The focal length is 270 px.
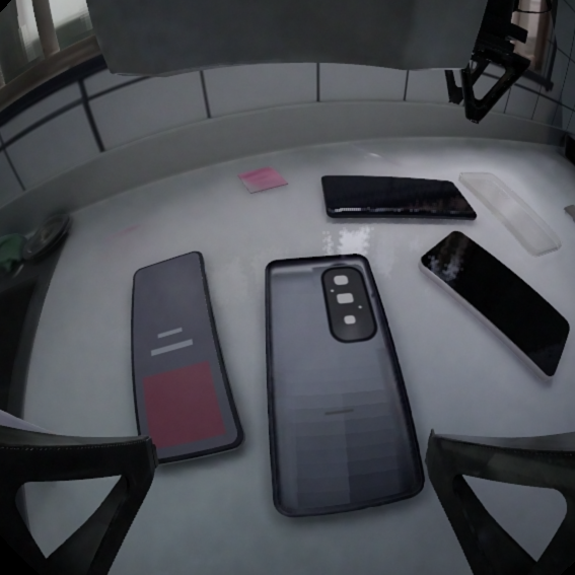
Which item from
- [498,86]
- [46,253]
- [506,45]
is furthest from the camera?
[46,253]

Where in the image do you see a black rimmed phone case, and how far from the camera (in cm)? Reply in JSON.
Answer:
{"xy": [320, 318], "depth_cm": 17.9}

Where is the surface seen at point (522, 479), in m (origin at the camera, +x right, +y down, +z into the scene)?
(0.047, 0.040, 0.031)

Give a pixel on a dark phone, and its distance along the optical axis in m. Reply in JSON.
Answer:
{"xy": [432, 202], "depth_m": 0.244}

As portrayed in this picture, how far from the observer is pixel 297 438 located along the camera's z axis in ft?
0.44

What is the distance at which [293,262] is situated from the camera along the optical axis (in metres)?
0.20

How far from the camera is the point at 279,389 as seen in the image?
151 mm

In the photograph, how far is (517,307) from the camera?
6.31 inches

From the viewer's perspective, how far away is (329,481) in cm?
11.7

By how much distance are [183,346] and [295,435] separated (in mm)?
87

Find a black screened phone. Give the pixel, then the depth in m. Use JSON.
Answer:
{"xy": [484, 297], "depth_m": 0.170}

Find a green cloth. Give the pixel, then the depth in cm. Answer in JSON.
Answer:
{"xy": [1, 264], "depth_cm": 22.8}

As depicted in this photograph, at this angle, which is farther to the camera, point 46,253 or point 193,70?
point 46,253

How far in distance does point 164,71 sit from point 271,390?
153mm

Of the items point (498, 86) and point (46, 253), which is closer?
point (498, 86)

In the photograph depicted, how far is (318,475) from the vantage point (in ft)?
0.39

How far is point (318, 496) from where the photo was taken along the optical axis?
11.2 centimetres

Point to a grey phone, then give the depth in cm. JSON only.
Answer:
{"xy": [163, 297], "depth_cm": 18.9}

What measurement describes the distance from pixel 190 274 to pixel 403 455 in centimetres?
18.8

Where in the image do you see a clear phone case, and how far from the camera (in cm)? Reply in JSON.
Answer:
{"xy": [494, 188], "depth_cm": 27.7}

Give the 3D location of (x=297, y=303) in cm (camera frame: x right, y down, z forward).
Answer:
(0.7, 1.1, 18.7)

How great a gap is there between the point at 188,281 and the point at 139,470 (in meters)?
0.15

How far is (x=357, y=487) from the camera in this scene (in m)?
0.11
